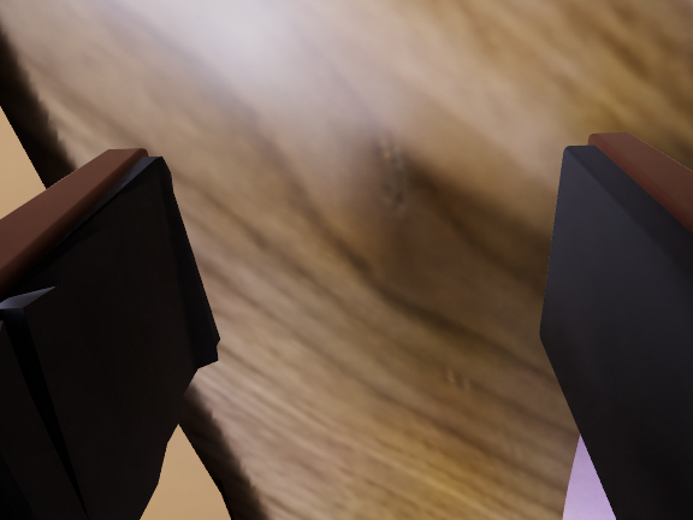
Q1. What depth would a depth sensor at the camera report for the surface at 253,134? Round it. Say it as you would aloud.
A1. four inches

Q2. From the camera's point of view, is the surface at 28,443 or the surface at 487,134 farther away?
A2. the surface at 487,134

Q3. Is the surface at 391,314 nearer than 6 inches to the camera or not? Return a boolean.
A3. true

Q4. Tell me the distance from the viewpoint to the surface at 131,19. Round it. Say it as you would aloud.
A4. four inches

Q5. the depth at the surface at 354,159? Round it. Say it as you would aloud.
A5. four inches

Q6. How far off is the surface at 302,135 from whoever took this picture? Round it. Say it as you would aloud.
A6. four inches

